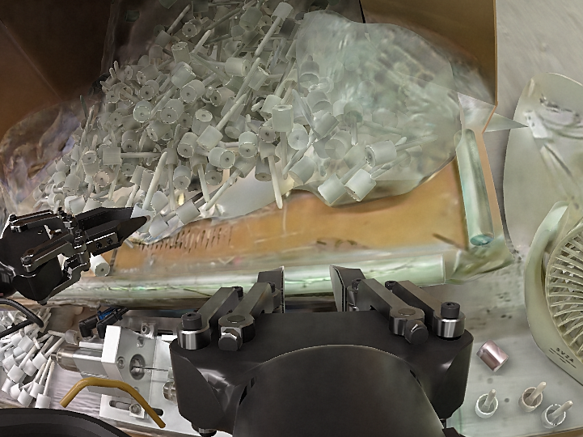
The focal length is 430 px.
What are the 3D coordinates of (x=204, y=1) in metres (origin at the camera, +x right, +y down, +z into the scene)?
(-0.119, -0.293, 0.522)

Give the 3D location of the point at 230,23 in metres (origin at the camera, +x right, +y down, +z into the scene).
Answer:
(-0.080, -0.247, 0.504)

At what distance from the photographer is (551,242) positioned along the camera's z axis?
0.276 metres

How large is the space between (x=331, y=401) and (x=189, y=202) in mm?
391

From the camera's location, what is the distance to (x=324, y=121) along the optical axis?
0.383 metres

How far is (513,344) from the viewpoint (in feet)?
1.207

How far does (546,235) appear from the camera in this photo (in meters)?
0.274

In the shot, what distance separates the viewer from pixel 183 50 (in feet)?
1.519

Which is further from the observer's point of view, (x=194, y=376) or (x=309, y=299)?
(x=309, y=299)

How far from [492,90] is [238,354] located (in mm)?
398

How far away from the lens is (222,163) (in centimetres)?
41.5

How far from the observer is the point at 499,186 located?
47.7cm

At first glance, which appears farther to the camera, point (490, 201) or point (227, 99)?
point (227, 99)

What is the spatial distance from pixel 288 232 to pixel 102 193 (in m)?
0.263

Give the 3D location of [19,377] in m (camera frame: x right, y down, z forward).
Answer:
(-0.399, 0.232, 0.512)

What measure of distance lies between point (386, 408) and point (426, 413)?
0.011m

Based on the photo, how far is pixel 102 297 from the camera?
0.426 metres

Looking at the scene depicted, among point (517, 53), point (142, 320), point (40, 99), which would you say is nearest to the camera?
point (142, 320)

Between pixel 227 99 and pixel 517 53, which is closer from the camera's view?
pixel 227 99

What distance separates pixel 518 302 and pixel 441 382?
343 mm

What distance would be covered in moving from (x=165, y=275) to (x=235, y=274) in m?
0.078

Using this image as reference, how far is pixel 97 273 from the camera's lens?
1.442 feet

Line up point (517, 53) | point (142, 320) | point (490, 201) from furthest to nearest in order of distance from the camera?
point (517, 53)
point (142, 320)
point (490, 201)
